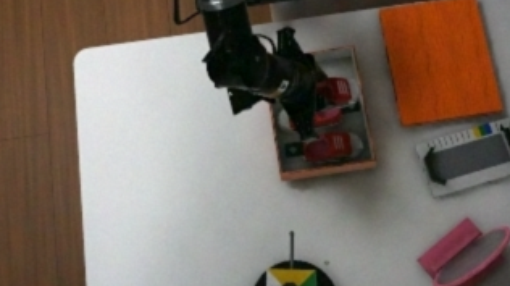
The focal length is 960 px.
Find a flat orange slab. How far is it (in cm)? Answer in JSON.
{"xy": [459, 71], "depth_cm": 149.7}
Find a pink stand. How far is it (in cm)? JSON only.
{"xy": [472, 233], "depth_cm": 140.0}
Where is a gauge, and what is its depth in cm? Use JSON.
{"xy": [494, 160], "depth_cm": 145.6}
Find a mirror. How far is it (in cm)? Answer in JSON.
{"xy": [459, 265], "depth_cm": 135.1}
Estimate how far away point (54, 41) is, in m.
2.432
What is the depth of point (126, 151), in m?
1.535
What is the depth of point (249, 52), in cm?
118.4
